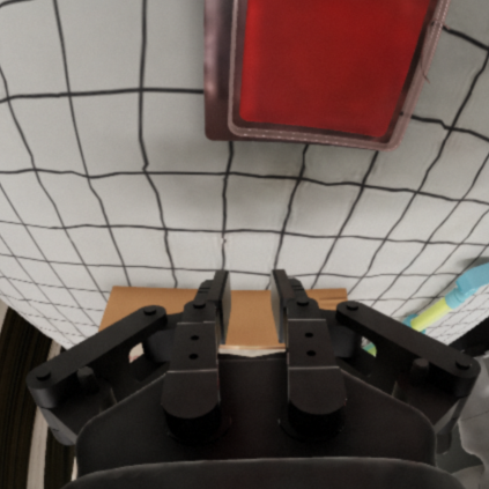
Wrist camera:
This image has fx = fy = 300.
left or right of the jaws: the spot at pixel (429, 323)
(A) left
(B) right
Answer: (B)
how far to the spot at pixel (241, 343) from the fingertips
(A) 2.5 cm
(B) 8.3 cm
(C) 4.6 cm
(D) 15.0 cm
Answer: (B)
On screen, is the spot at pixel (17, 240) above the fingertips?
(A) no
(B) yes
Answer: (B)
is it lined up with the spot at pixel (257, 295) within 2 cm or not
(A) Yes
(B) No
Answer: (B)
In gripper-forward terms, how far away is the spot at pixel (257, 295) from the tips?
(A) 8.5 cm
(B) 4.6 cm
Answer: (A)
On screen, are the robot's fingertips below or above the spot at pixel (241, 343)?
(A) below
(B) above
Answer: (B)
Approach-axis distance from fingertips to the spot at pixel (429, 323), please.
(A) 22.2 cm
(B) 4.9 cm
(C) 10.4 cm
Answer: (C)
